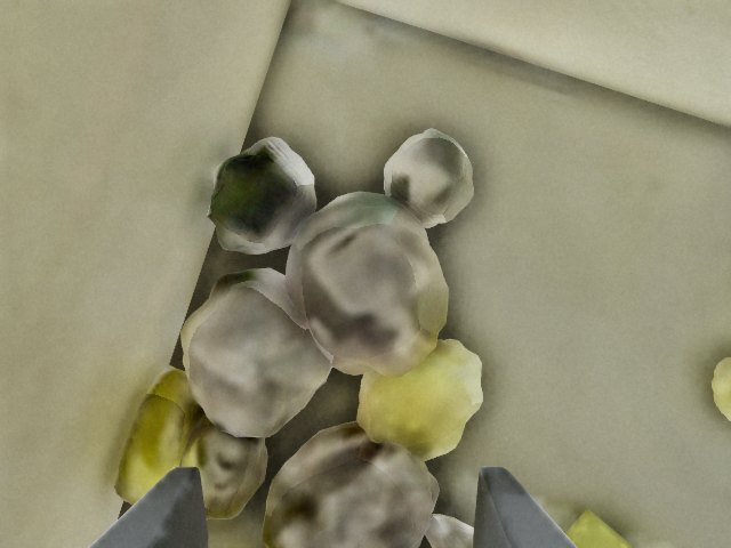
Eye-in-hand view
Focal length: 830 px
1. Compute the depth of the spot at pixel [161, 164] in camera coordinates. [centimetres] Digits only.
15.1
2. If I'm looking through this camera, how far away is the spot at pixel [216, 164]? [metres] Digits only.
0.179
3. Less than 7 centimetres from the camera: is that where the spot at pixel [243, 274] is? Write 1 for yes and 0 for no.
0
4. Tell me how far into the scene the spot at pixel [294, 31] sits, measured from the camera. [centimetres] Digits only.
18.9
